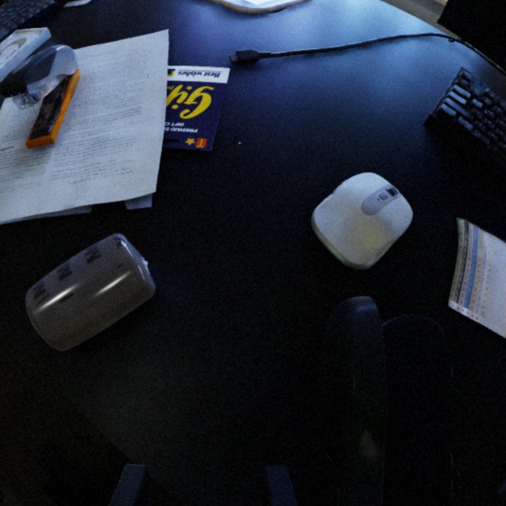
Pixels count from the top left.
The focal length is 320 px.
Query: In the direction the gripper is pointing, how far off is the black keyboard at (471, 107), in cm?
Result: 18.8
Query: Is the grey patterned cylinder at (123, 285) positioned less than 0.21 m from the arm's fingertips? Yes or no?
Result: Yes
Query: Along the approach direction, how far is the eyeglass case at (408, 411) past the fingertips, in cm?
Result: 5.5
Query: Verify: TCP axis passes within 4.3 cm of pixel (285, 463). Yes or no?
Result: No
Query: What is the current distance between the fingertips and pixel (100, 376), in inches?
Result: 5.4
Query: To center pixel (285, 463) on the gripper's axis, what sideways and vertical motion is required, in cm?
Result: right by 4.7, then down by 5.7
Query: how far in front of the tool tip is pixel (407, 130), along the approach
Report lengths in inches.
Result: 8.1
